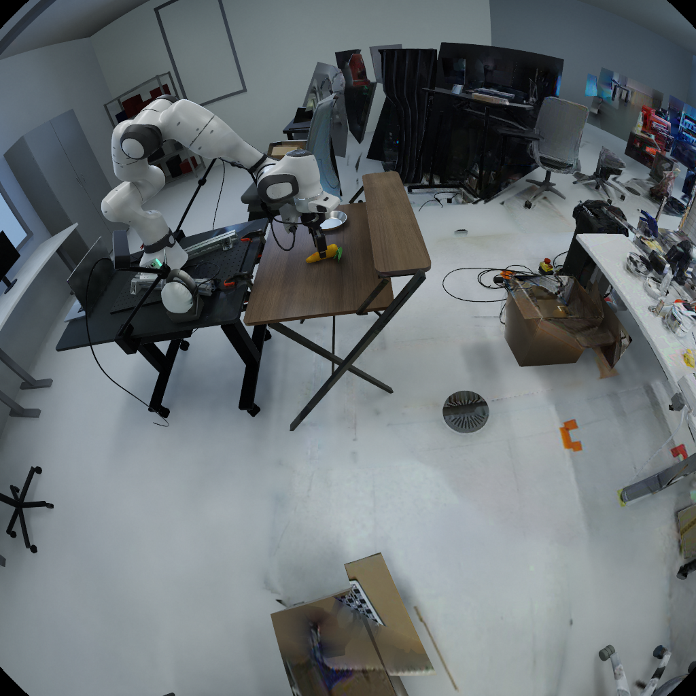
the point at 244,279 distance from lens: 1.01 m
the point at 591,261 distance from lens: 1.50 m
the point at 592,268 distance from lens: 1.55 m
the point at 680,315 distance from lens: 0.75 m
